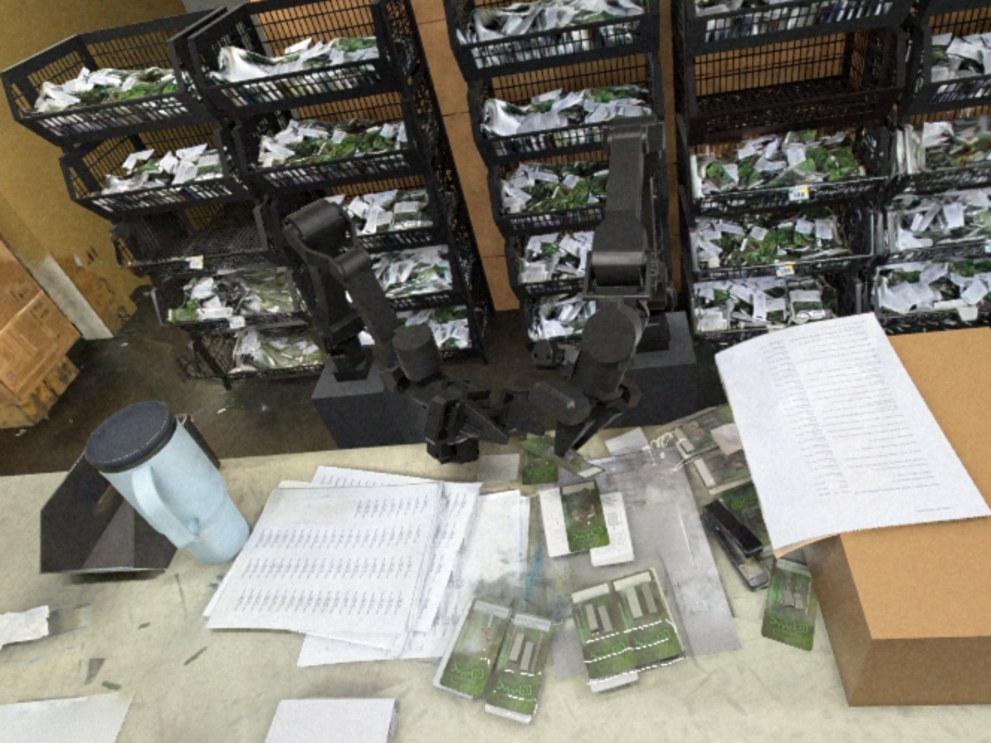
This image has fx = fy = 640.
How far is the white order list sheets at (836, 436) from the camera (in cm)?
72.2
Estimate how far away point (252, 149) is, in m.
2.081
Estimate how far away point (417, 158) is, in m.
2.014
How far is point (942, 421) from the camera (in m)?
0.729
